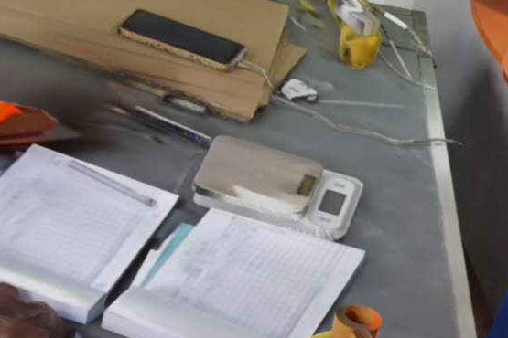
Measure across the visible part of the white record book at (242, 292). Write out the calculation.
Real size: about 22.8 cm
Opposite edges: (145, 257), (322, 321)
Apparent size = sqrt((322 - 145)^2 + (321 - 257)^2) = 188 px
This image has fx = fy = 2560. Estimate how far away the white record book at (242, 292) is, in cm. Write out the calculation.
Depth = focal length * real size / apparent size = 2560 * 22.8 / 188 = 310.5 cm
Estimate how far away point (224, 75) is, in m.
3.48
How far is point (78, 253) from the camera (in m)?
3.04
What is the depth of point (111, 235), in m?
3.09
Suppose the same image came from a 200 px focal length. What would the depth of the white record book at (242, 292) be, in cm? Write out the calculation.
Depth = focal length * real size / apparent size = 200 * 22.8 / 188 = 24.3 cm
